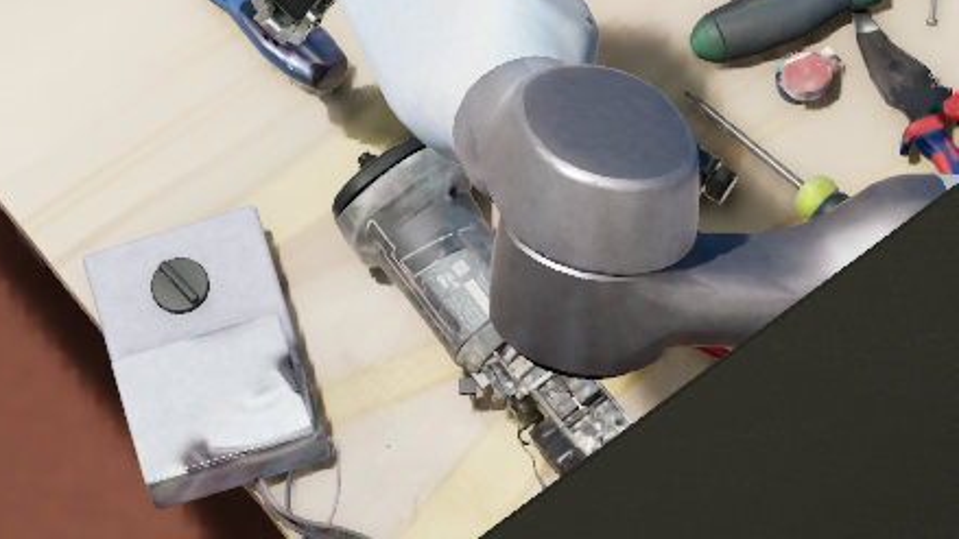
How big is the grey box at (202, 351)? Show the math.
Actual span ≈ 15.5 cm
Endpoints: (166, 229), (243, 484)
Apparent span = √((243 − 166)² + (484 − 229)²) = 266 px
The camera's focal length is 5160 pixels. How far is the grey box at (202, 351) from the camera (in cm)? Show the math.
Depth = focal length × actual span ÷ apparent span = 5160 × 15.5 ÷ 266 = 300.7 cm
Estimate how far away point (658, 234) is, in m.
2.337
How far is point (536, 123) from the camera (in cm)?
235.7
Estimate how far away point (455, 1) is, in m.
2.501
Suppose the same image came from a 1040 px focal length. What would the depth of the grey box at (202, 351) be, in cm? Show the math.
Depth = focal length × actual span ÷ apparent span = 1040 × 15.5 ÷ 266 = 60.6 cm
